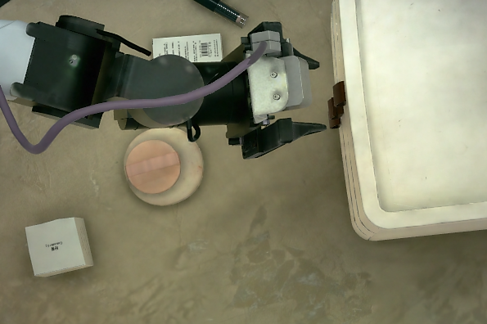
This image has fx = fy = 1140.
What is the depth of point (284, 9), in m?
1.307
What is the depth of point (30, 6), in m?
1.307
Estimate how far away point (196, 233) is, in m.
1.282
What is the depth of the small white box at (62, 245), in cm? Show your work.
Actual size ≈ 6.9 cm
Edge pixels: (29, 253), (88, 239)
Size in pixels = √((88 - 29)² + (253 - 239)²) = 61 px
Distance from the camera = focal length · actual size / size in pixels = 1140 · 6.9 / 61 = 129.0 cm
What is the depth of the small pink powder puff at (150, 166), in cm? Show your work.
Actual size ≈ 6.1 cm
Edge pixels: (125, 166), (180, 166)
Size in pixels = 180 - 125 = 55 px
Distance from the camera = focal length · actual size / size in pixels = 1140 · 6.1 / 55 = 126.4 cm
